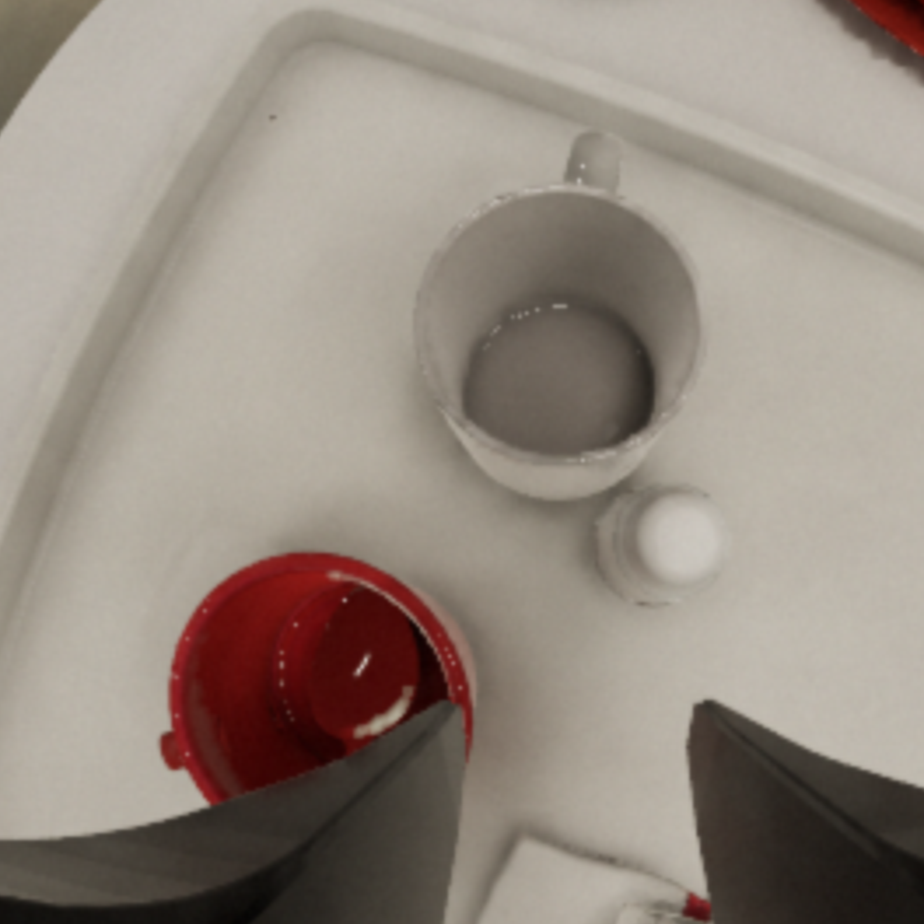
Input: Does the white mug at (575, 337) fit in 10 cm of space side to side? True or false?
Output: True.
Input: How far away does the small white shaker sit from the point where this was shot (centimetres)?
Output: 22.8 cm.
